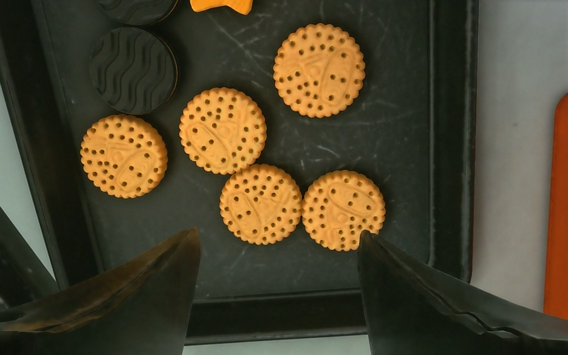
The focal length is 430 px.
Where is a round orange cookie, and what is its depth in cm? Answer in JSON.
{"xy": [115, 163], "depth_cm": 24.3}
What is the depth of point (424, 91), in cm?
23.6
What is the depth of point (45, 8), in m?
0.23
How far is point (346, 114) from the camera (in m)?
0.24
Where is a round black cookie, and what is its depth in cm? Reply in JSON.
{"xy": [122, 65], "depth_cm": 22.6}
